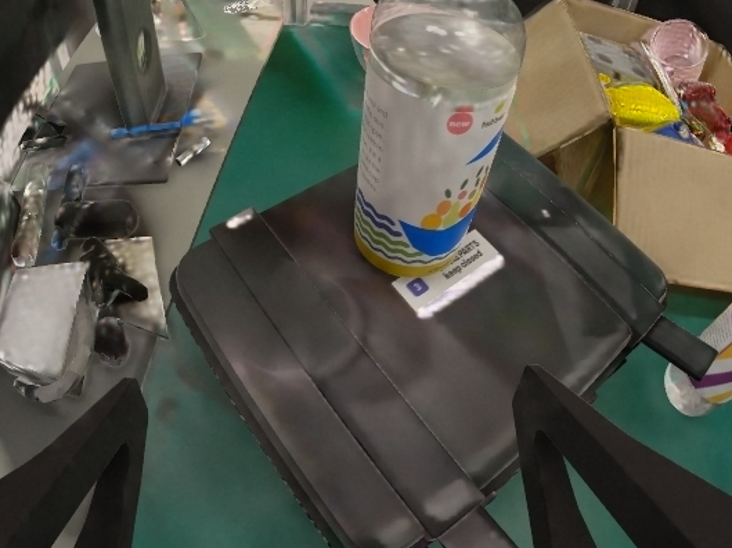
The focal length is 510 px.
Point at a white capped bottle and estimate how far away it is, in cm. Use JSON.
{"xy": [407, 219], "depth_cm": 23.8}
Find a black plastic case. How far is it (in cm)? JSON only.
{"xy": [350, 407], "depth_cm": 23.2}
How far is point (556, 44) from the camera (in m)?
0.490
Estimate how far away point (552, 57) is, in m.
0.486
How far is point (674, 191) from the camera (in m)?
0.369
